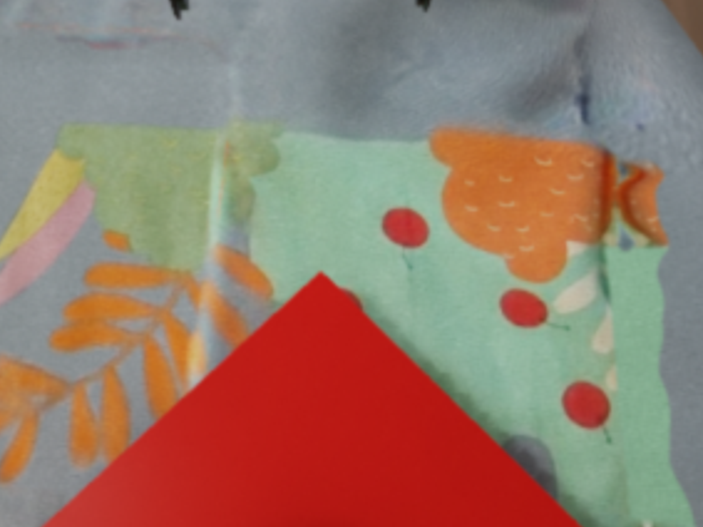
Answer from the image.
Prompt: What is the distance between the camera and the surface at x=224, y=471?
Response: 28.6 cm.

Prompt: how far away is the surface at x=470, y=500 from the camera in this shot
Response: 28.9 cm.

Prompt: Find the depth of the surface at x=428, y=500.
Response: 28.8 cm.

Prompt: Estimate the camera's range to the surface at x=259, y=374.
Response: 29.9 cm.

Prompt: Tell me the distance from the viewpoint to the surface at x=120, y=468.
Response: 28.4 cm.

